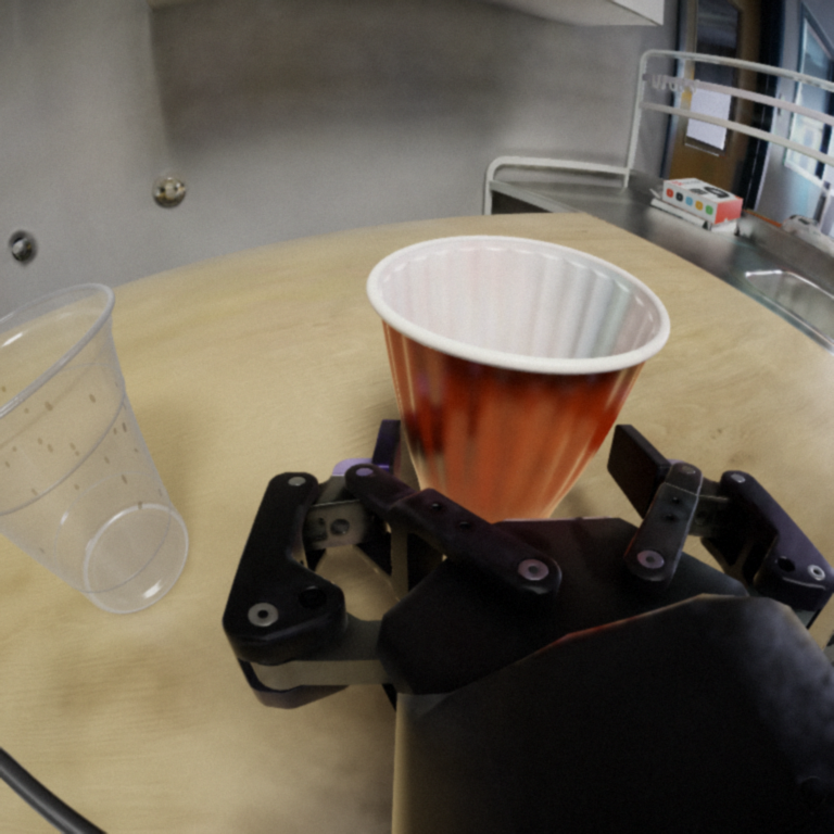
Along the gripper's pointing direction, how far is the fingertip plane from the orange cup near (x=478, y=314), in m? 0.029 meters
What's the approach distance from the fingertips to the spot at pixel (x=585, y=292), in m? 0.009 meters
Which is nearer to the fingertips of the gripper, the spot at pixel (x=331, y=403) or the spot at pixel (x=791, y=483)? the spot at pixel (x=331, y=403)
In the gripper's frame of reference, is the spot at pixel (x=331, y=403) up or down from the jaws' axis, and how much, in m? down 0.018 meters
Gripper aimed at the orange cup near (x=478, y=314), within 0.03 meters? no
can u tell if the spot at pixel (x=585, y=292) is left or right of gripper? right
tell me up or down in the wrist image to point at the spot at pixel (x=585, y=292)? up
